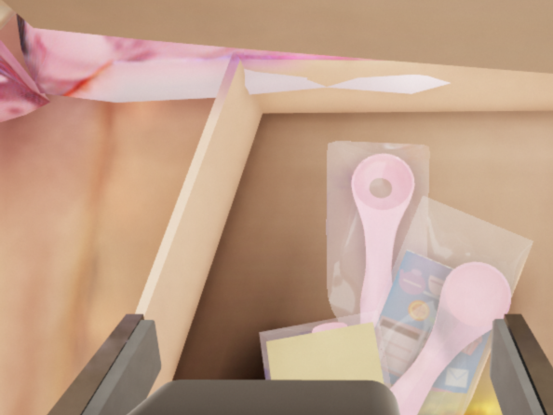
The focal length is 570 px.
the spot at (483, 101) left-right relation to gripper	Right.
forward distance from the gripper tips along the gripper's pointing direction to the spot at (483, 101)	225 millimetres.
